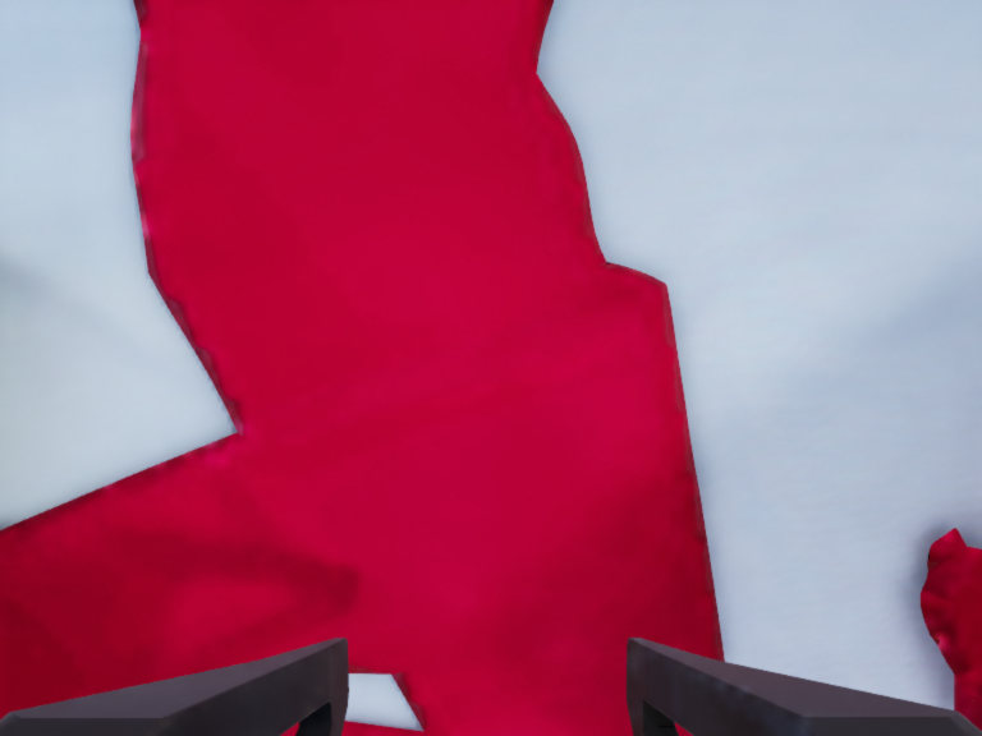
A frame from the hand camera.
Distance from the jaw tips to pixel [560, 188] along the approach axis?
Roughly 1.7 in

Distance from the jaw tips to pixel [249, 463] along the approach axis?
Roughly 2.3 in

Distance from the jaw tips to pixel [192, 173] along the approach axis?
Roughly 1.7 in

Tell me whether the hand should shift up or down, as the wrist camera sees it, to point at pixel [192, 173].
Up

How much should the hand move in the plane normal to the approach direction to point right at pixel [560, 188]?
0.8 in to the right, then 4.2 in up

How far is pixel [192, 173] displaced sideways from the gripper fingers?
3.1 in to the left

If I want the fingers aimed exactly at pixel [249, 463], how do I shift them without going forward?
2.8 in to the left, then 1.2 in up

